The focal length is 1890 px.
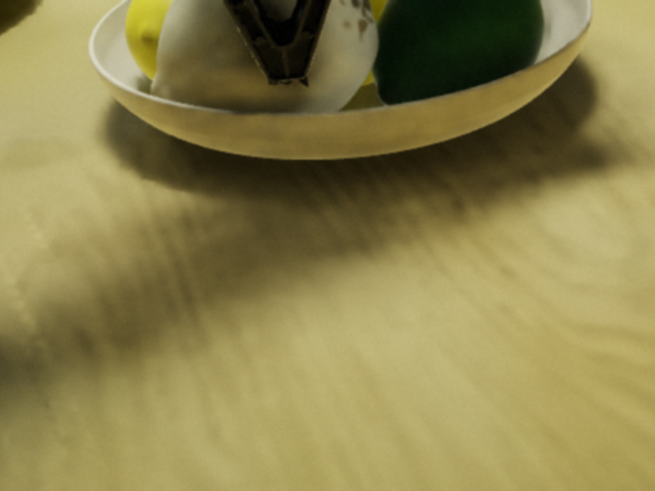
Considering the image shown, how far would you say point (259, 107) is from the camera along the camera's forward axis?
650 mm

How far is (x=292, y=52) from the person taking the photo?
2.063 feet

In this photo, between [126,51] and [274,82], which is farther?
[126,51]

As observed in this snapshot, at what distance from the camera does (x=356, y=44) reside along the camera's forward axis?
0.65 m

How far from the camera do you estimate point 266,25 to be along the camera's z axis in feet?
2.04

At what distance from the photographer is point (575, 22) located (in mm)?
729

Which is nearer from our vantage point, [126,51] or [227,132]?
[227,132]

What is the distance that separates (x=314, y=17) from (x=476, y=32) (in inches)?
2.71

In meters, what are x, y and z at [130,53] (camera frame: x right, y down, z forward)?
(-0.079, -0.077, 0.753)

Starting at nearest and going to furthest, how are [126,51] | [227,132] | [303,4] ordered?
[303,4], [227,132], [126,51]

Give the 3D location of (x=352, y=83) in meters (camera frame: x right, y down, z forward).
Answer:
(0.009, -0.056, 0.657)

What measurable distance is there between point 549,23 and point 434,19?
3.96 inches

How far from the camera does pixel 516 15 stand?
66.9cm

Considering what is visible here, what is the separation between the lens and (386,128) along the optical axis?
2.125ft

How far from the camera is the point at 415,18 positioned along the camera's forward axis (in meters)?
0.67

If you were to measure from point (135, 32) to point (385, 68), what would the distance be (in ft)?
0.33

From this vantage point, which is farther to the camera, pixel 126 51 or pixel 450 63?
pixel 126 51

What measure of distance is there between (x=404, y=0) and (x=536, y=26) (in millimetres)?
49

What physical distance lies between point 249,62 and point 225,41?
11mm

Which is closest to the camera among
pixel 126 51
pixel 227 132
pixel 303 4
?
pixel 303 4

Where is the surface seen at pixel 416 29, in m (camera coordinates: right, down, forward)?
(0.031, -0.076, 0.664)

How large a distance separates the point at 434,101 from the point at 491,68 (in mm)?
34

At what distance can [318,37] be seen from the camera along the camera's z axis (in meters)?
0.62
